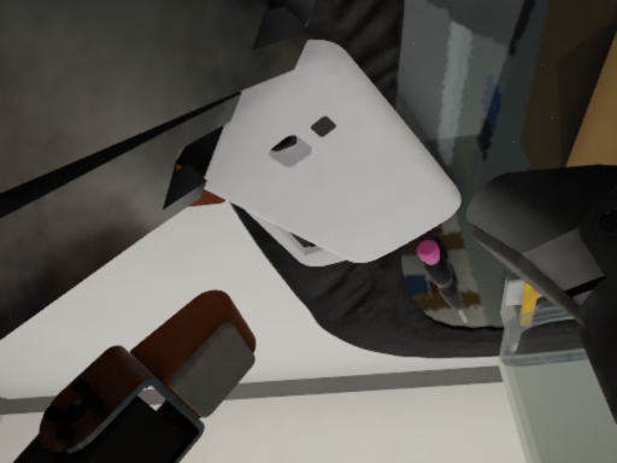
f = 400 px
As far as I can tell, the small screwdriver at column 430, row 256 is 21.9 cm from the camera.
The distance from the small screwdriver at column 430, row 256 to pixel column 433, row 248 is 0.4 cm.
Looking through the camera, pixel column 221, row 121 is about 6.8 cm away.
Pixel column 227, row 381 sits 12.6 cm from the camera.
Looking through the camera, pixel column 524, row 271 is about 8.1 cm away.
